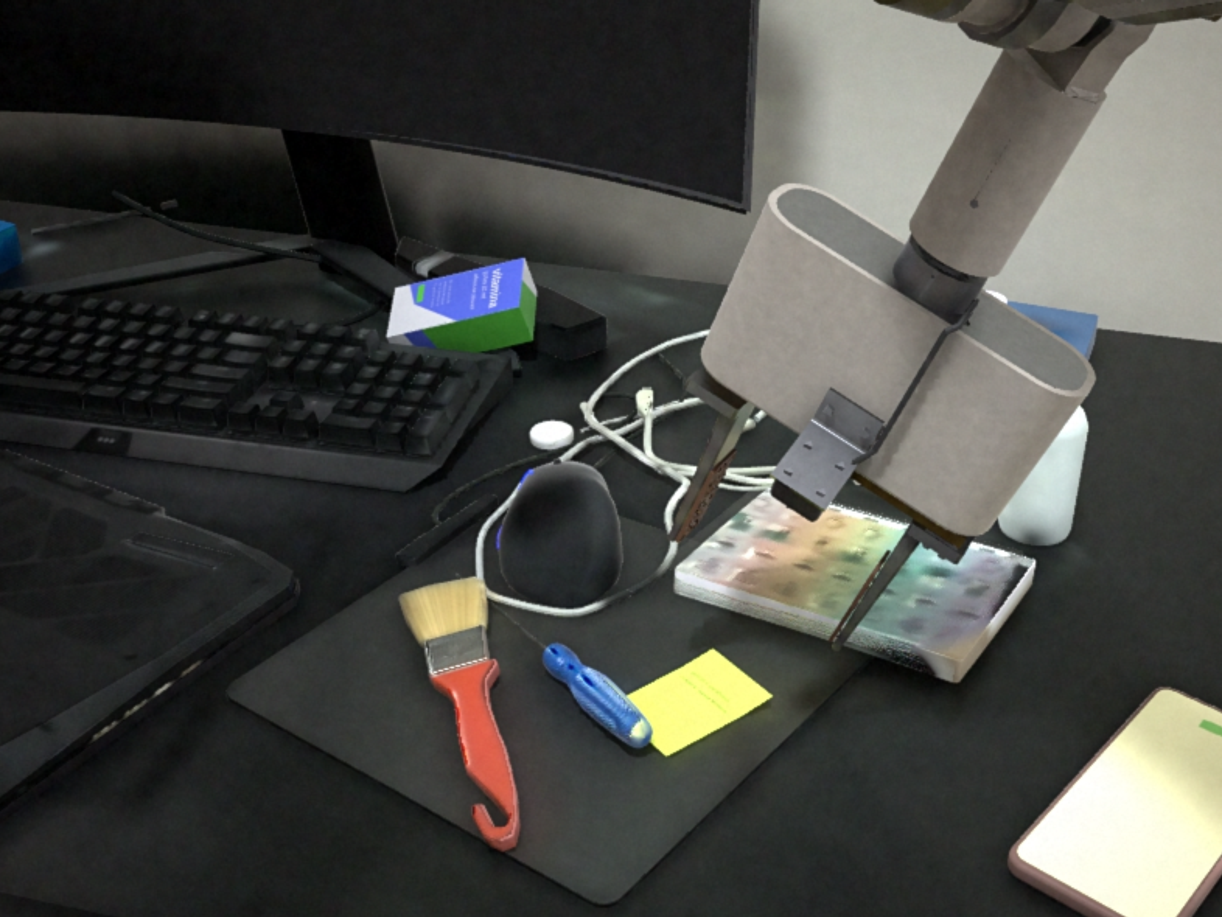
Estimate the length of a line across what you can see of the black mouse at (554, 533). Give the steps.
Actual span ≈ 6.8 cm
Opposite edges: (497, 539), (620, 528)
Apparent span = sqrt((620 - 497)^2 + (539 - 528)^2) = 123 px
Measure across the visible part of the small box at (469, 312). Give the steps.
Actual span ≈ 10.8 cm
Opposite edges: (387, 332), (536, 297)
Apparent span = sqrt((536 - 387)^2 + (332 - 297)^2) = 153 px
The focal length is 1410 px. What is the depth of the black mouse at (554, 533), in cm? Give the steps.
Depth = focal length * actual span / apparent span = 1410 * 6.8 / 123 = 78.0 cm
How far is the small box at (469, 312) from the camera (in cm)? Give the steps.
Depth = focal length * actual span / apparent span = 1410 * 10.8 / 153 = 99.5 cm
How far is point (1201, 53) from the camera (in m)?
1.05
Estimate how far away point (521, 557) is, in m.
0.77
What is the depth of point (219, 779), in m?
0.65
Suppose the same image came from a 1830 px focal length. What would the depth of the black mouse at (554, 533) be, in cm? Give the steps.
Depth = focal length * actual span / apparent span = 1830 * 6.8 / 123 = 101.2 cm
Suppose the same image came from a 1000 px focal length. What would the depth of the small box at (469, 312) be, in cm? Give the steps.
Depth = focal length * actual span / apparent span = 1000 * 10.8 / 153 = 70.6 cm
